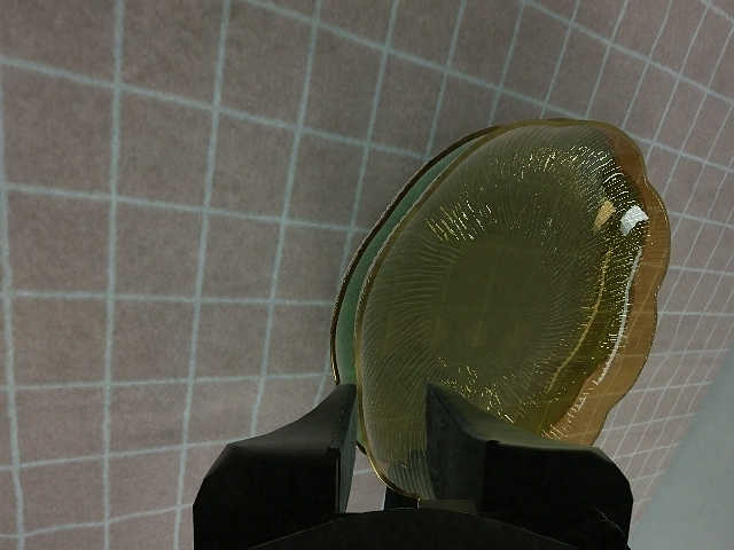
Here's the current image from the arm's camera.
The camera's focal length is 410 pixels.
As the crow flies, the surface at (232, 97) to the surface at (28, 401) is 17.7 cm.
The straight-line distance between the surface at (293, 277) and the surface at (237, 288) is 3.1 cm.
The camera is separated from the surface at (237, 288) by 22.4 cm.
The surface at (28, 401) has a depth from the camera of 20.0 cm.
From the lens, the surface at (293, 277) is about 23.5 cm away.
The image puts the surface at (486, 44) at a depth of 23.4 cm.
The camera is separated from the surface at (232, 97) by 18.9 cm.
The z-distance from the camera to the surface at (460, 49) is 22.8 cm.
